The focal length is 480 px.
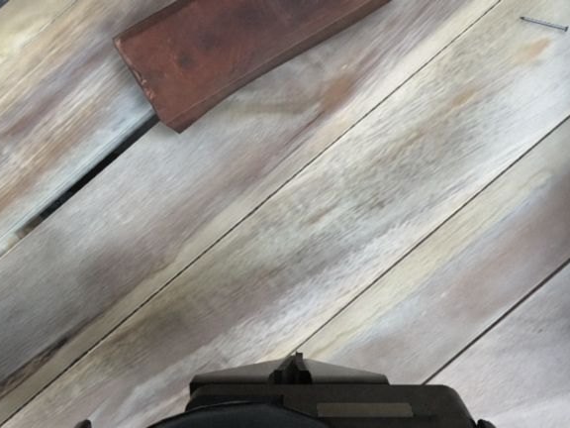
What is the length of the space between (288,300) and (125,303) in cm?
8.7

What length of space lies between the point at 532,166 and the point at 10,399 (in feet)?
0.998

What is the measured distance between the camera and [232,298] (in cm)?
25.7

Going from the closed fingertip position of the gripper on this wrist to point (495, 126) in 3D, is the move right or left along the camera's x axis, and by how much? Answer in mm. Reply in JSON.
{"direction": "right", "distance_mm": 106}

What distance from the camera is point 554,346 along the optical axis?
0.247 metres

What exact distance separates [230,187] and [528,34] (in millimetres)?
178

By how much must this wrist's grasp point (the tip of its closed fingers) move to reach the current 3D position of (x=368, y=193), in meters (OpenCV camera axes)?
(0.040, -0.077, 0.049)

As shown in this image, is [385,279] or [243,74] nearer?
[243,74]

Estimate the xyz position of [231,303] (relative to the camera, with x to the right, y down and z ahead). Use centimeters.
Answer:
(-2.9, 4.8, 25.7)

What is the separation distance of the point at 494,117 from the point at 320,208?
0.104 m

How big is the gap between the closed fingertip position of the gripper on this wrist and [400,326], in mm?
75

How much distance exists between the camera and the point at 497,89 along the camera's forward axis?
0.249 meters

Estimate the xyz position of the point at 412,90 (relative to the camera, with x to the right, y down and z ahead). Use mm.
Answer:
(67, -65, 251)

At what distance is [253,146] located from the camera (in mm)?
256

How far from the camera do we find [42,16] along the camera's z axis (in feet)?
0.861

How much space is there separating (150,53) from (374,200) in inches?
5.25

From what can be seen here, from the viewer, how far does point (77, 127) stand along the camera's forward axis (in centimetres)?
26.1

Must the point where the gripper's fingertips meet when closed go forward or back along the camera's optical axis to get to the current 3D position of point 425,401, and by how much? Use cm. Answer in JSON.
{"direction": "back", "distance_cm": 8.8}

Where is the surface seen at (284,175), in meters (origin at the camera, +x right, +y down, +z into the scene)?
(0.000, -0.020, 0.255)

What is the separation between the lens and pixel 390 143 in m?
0.252

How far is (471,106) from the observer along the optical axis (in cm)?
24.9

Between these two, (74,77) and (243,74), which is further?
(74,77)

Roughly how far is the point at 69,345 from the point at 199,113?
0.141m

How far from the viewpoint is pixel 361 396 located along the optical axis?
0.387 ft
